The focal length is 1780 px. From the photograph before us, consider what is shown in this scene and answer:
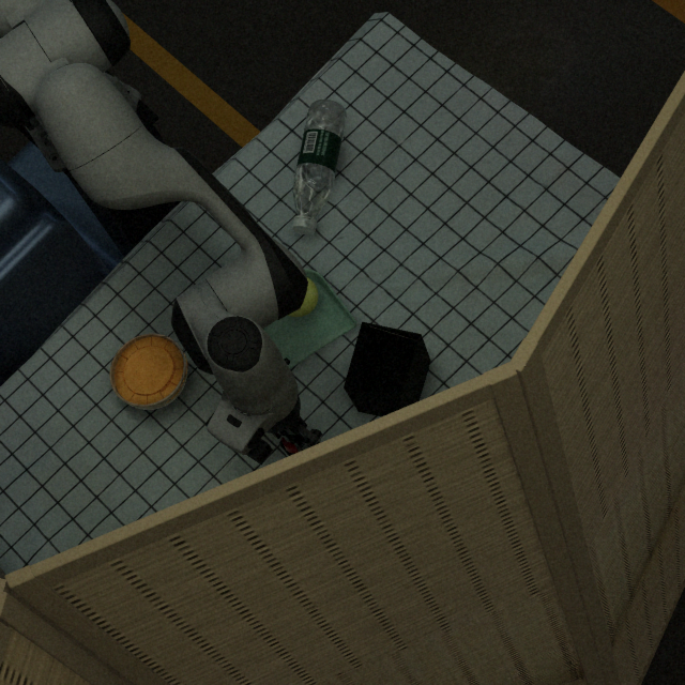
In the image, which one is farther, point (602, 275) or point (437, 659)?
point (437, 659)

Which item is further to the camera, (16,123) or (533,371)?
(16,123)

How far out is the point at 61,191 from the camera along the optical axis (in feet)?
11.11

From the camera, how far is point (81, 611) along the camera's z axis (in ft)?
5.48

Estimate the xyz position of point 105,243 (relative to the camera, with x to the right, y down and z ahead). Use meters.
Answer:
(-0.441, -0.184, 3.319)

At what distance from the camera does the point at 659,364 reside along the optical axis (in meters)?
2.08

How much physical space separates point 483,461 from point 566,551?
370mm

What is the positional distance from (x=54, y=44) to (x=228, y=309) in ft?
1.31

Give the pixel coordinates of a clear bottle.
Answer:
[324, 151]

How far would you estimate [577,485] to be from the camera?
6.442 feet

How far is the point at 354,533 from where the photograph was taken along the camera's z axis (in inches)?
68.94

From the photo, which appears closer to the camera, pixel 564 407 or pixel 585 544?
pixel 564 407

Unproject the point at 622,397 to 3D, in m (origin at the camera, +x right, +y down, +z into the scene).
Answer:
(0.310, 0.061, 1.975)

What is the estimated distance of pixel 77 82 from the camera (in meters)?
2.18

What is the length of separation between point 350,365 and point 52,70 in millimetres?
602

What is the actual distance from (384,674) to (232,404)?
1.318ft

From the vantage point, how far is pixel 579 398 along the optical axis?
179.5 cm

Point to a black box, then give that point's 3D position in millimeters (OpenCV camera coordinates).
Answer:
(400, 356), at (86, 21, 2617)

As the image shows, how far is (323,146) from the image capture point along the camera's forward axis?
107.43 inches
